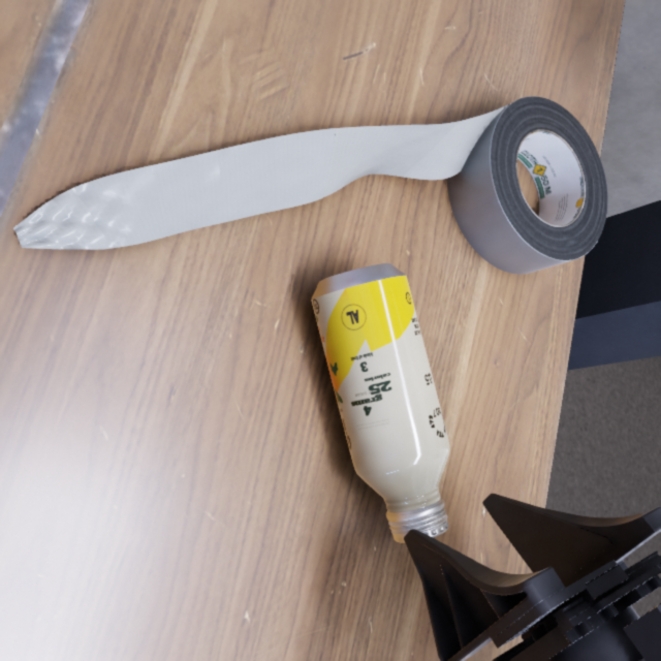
1. Find the depth of the gray duct tape at (x=478, y=172).
about 62.7 cm
2. Find the depth of the point at (x=76, y=241).
about 47.8 cm
3. Find the depth of the point at (x=575, y=589).
about 40.1 cm
4. Find the depth of the point at (x=98, y=186).
about 48.5 cm
